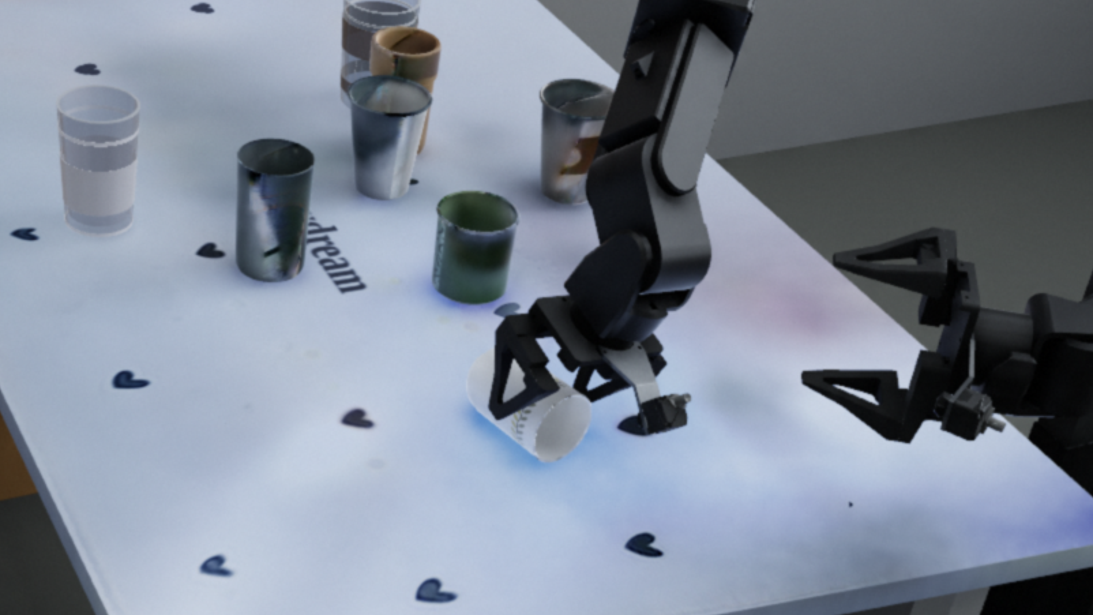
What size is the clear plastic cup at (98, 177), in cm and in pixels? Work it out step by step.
Real size ≈ 13.9 cm
Edges: (98, 84), (98, 236)
Size in the image = 236 - 84 = 152 px
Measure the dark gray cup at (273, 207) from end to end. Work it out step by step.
Real size ≈ 12.9 cm
Edges: (271, 282), (276, 139)
Size in the image = √((276 - 271)² + (282 - 139)²) = 143 px
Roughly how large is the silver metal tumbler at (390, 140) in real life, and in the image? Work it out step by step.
Real size ≈ 12.2 cm
Edges: (390, 75), (390, 200)
Size in the image = 200 - 75 = 125 px
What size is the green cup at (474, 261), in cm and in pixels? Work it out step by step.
Real size ≈ 10.6 cm
Edges: (471, 305), (479, 191)
Size in the image = √((479 - 471)² + (305 - 191)²) = 114 px
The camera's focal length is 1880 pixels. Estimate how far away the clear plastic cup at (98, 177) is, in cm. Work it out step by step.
Depth = focal length · real size / size in the image = 1880 · 13.9 / 152 = 171.9 cm
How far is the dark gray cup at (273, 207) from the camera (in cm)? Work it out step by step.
Depth = focal length · real size / size in the image = 1880 · 12.9 / 143 = 169.6 cm
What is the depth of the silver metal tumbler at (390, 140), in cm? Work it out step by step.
Depth = focal length · real size / size in the image = 1880 · 12.2 / 125 = 183.5 cm
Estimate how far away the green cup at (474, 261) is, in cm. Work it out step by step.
Depth = focal length · real size / size in the image = 1880 · 10.6 / 114 = 174.8 cm
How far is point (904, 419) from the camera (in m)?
1.360
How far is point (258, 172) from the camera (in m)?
1.637
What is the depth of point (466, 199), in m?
1.713
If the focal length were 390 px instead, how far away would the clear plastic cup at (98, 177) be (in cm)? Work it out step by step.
Depth = focal length · real size / size in the image = 390 · 13.9 / 152 = 35.7 cm
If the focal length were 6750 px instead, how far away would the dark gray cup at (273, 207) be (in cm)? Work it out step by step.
Depth = focal length · real size / size in the image = 6750 · 12.9 / 143 = 608.9 cm
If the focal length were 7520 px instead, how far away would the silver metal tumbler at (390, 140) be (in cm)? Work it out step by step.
Depth = focal length · real size / size in the image = 7520 · 12.2 / 125 = 734.0 cm
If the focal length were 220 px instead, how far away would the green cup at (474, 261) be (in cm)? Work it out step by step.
Depth = focal length · real size / size in the image = 220 · 10.6 / 114 = 20.5 cm
